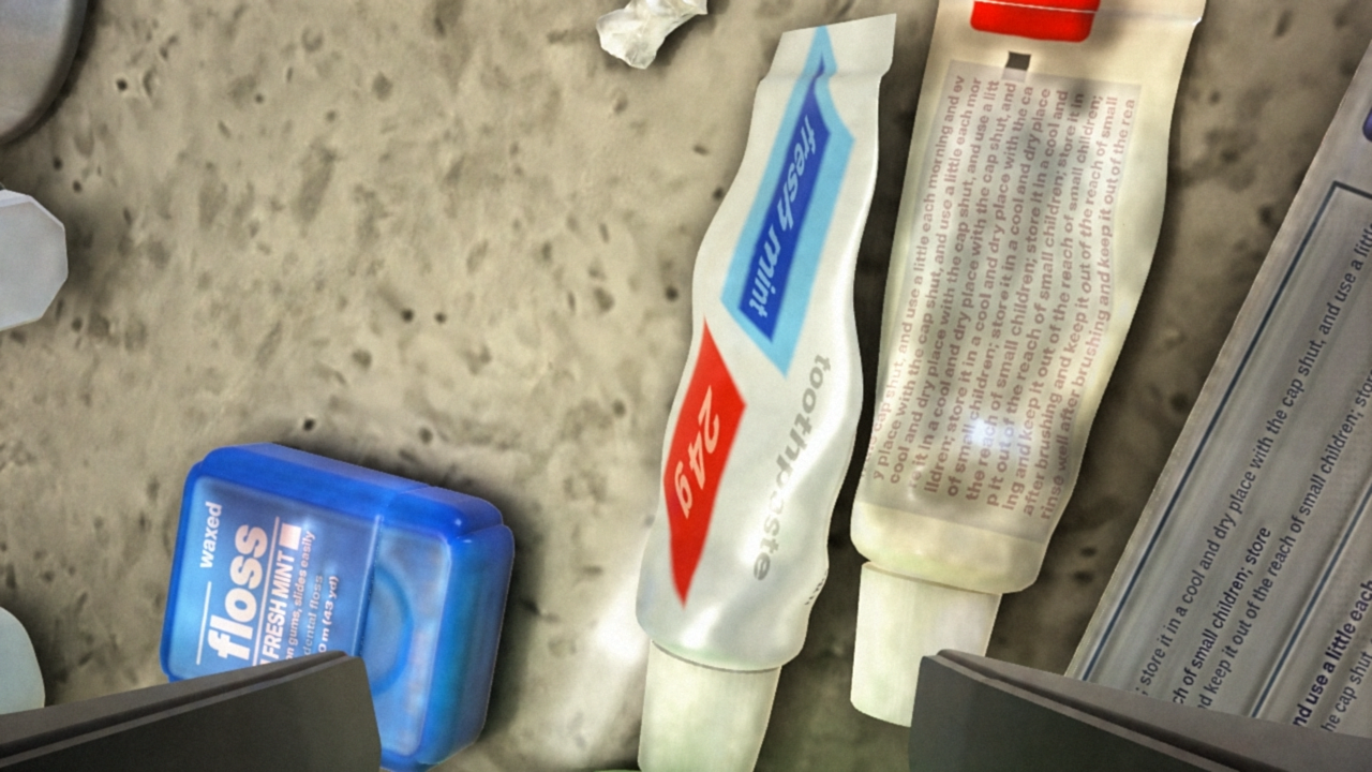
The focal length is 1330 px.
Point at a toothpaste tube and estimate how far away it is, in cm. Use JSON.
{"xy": [773, 280], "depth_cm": 16.5}
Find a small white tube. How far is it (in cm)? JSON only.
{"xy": [973, 387], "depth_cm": 16.2}
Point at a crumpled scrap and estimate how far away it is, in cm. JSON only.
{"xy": [640, 32], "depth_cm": 18.6}
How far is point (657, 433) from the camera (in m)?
0.194
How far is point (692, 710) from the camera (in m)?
0.171
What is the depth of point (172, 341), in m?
0.222
